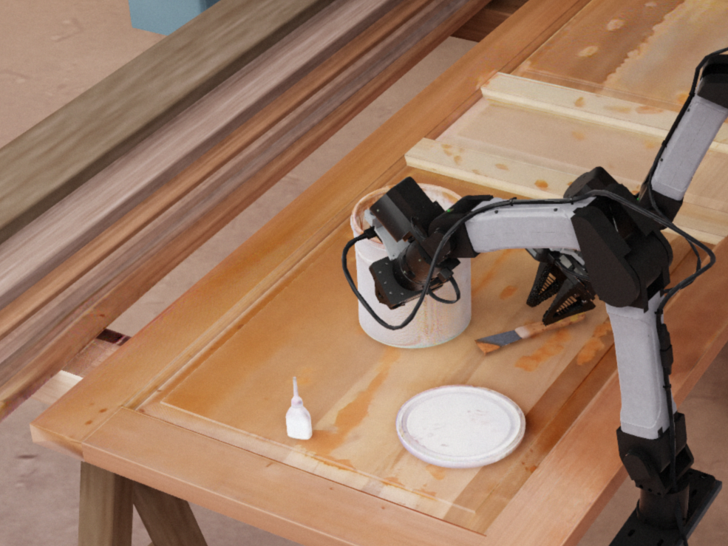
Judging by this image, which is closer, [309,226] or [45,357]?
[45,357]

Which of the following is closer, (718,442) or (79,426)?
(79,426)

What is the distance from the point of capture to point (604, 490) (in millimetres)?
2431

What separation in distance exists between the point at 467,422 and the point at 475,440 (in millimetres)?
42

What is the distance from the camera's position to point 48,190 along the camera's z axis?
3002 mm

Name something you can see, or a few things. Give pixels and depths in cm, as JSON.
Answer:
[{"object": "white bucket lid", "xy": [485, 434], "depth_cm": 253.2}, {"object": "small white glue bottle", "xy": [295, 417], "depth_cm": 254.4}, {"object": "putty knife", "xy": [487, 346], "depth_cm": 271.2}]

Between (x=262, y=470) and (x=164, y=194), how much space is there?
73.7 cm

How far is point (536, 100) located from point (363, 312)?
78.6 cm

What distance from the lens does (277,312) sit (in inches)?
111.62

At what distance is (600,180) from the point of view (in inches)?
105.10

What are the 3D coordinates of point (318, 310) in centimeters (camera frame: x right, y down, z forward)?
(-7.1, 6.0, 283.3)

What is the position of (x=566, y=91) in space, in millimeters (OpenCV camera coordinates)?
(382, -342, 3382)

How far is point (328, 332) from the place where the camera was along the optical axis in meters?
2.781

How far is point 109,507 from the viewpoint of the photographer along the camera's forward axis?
288.5 cm

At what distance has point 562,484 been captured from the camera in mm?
2441

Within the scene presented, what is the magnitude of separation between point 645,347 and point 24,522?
1863 millimetres

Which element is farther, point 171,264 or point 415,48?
point 415,48

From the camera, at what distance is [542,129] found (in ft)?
10.765
